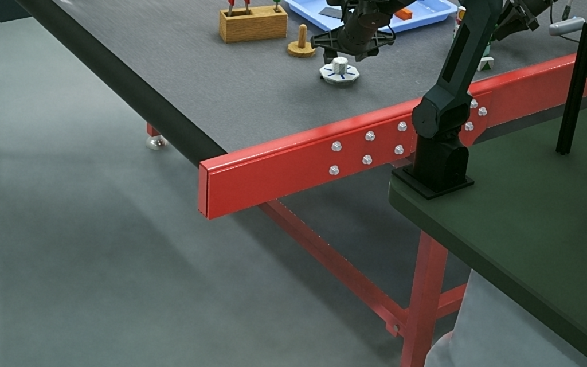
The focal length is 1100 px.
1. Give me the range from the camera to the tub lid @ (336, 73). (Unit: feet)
7.3 ft
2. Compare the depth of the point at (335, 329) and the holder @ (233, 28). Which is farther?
the point at (335, 329)
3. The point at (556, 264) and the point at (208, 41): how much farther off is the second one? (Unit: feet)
1.8 ft
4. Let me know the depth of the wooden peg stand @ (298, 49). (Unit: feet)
7.6 ft
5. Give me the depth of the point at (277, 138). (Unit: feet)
6.7 ft
